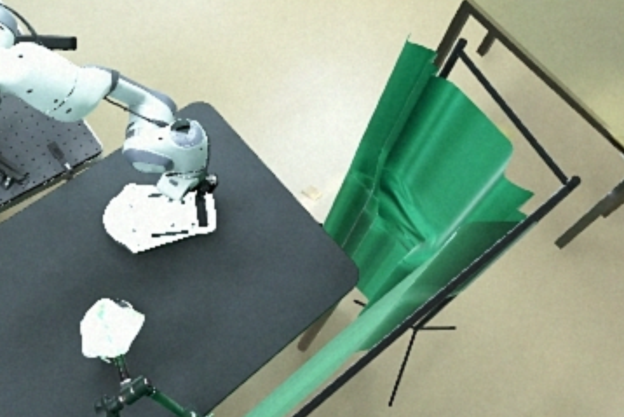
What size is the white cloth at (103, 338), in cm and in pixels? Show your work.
Physical size ≈ 13.1 cm
Endpoints: (92, 357), (121, 307)
Size in pixels = √((121 - 92)² + (357 - 307)²) = 58 px
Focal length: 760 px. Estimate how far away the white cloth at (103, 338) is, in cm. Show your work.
Depth = focal length × physical size / size in pixels = 760 × 13.1 / 58 = 171.7 cm
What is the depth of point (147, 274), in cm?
192.0
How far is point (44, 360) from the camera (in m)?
1.784
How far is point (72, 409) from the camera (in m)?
1.746
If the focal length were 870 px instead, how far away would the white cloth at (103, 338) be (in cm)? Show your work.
Depth = focal length × physical size / size in pixels = 870 × 13.1 / 58 = 196.5 cm
